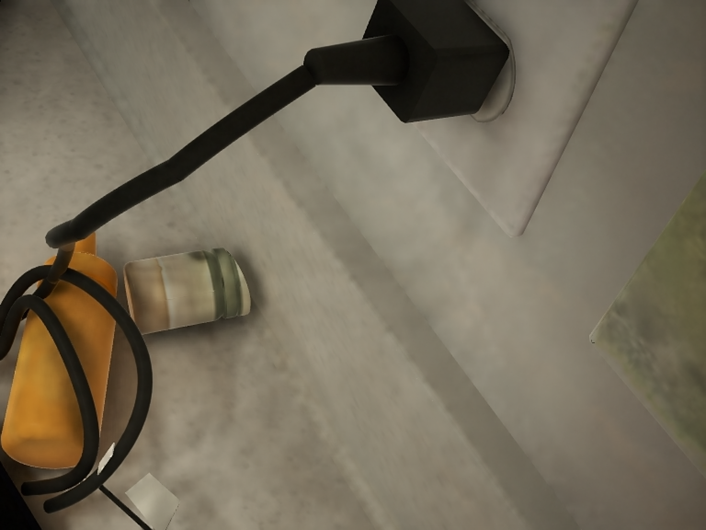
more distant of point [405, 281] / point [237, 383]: point [237, 383]
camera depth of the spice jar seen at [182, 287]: 371 mm
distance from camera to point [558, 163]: 209 mm
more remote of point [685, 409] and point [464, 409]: point [464, 409]
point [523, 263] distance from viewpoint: 235 mm
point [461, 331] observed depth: 277 mm
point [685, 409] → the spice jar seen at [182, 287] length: 235 mm
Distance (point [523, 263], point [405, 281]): 70 mm
